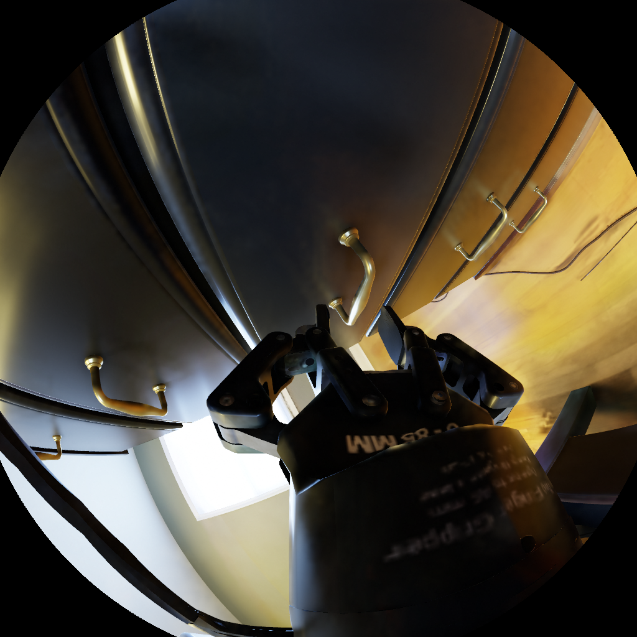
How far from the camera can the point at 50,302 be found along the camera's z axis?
66 mm

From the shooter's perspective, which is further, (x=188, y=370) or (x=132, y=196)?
(x=188, y=370)

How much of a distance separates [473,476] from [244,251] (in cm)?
13.4

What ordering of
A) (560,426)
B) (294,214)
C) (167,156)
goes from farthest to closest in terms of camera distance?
1. (560,426)
2. (294,214)
3. (167,156)

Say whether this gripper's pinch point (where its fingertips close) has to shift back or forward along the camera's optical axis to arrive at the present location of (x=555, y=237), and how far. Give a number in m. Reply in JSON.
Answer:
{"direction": "forward", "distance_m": 0.210}

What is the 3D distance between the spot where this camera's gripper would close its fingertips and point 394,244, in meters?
0.09

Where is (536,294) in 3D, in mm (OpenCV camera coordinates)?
(648, -71, 504)

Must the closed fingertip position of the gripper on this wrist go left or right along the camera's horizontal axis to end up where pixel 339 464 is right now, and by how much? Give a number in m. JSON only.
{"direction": "left", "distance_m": 0.019}

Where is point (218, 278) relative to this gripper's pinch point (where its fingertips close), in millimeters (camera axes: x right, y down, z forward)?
(-84, -22, -38)

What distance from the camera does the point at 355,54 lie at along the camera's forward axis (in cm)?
5.2

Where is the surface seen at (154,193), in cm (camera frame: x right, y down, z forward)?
(-7.3, -5.5, 7.9)

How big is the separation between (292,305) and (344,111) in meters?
0.16

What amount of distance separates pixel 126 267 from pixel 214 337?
0.11 meters

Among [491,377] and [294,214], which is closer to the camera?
[491,377]

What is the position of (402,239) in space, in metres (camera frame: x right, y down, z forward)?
(0.077, -0.072, 0.202)

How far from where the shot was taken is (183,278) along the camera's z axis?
121 millimetres

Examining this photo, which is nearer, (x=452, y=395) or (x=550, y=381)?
(x=452, y=395)

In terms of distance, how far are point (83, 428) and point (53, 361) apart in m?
0.19

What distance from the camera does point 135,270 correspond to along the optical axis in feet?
0.30

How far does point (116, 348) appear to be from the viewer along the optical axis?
0.12 meters

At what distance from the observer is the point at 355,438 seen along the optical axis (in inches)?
2.61

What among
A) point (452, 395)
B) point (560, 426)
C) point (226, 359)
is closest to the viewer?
point (452, 395)

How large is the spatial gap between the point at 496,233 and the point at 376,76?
0.814ft

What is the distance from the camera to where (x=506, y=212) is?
0.20 meters

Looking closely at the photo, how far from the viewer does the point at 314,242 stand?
0.492 feet

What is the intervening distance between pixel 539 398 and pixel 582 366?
24.2cm

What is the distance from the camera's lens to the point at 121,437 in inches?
10.63
